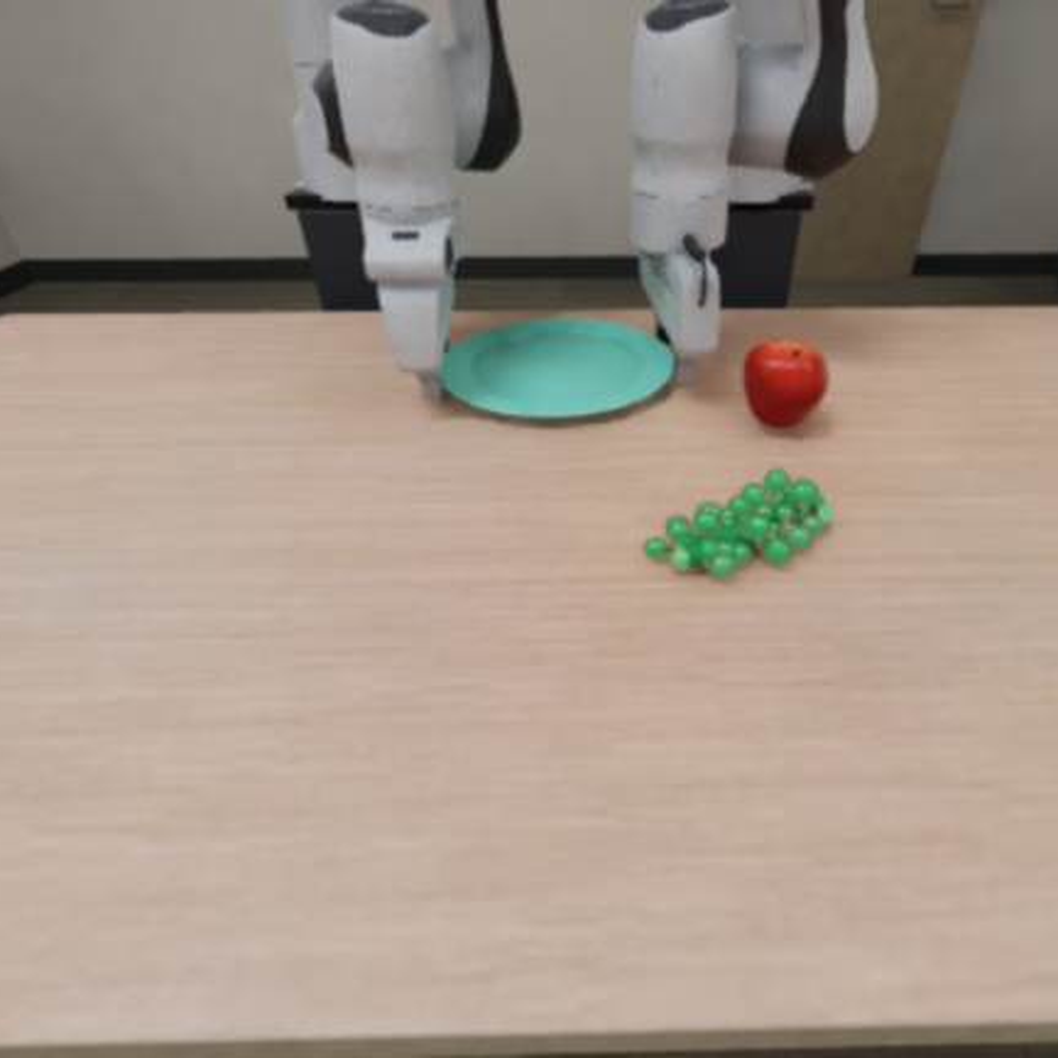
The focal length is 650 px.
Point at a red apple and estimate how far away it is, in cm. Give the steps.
Location: (787, 388)
Opposite edges: (778, 340), (795, 425)
Size in the image = sqrt((795 - 778)^2 + (425 - 340)^2) = 87 px
Physical size: about 7.6 cm
Distance from the camera = focal length * physical size / size in the image = 650 * 7.6 / 87 = 56.8 cm
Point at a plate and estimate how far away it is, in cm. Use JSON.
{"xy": [503, 361], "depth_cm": 69.8}
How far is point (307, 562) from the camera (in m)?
0.448
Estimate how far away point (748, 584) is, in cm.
43.0
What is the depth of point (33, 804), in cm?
30.9
